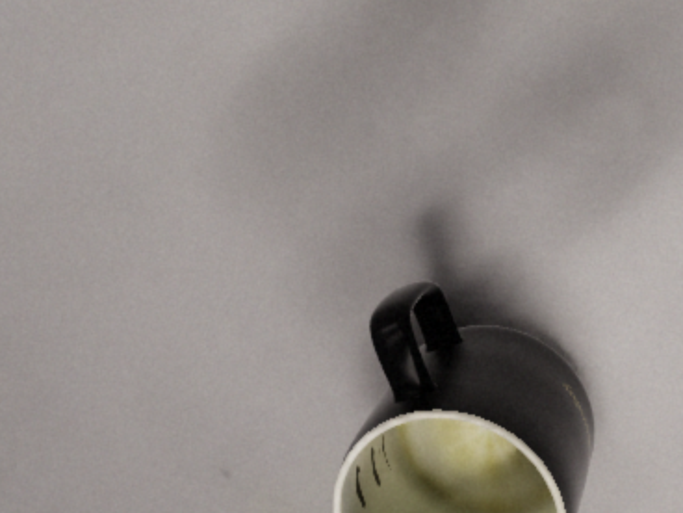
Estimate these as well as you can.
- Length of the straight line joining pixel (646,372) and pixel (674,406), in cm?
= 2.0
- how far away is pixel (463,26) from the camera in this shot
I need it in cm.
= 29.3
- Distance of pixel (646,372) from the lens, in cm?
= 28.8
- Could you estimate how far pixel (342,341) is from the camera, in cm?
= 33.8
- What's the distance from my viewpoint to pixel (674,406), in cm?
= 28.5
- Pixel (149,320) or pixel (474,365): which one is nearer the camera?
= pixel (474,365)
